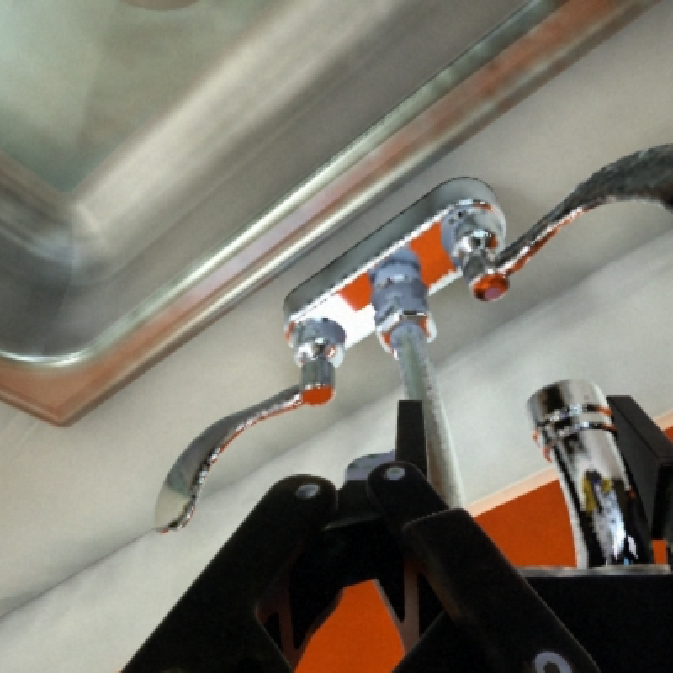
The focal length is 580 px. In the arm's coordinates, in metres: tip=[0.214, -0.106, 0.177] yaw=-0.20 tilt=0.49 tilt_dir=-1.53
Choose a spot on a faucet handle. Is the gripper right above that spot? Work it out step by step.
Faucet handle: pixel (194, 460)
Spot straight below the gripper: (423, 162)
Offset right in the image ≈ -0.132 m
Offset up in the image ≈ -0.119 m
Image right, in the arm's axes = (cos(yaw), sin(yaw)) = (cos(-0.20), sin(-0.20)) = (0.980, -0.199)
Image up, in the arm's axes = (-sin(yaw), cos(yaw)) = (0.199, 0.980)
Move = offset right × image right + offset up × image up = -0.132 × (0.980, -0.199) + (-0.119) × (0.199, 0.980) = (-0.153, -0.090) m
Target = tip + move = (0.214, -0.106) + (-0.153, -0.090) = (0.061, -0.196) m
Length of the move = √((-0.153)² + (-0.090)²) = 0.178 m
Lined up (within 0.02 m)? 0.178 ≥ 0.02, so no
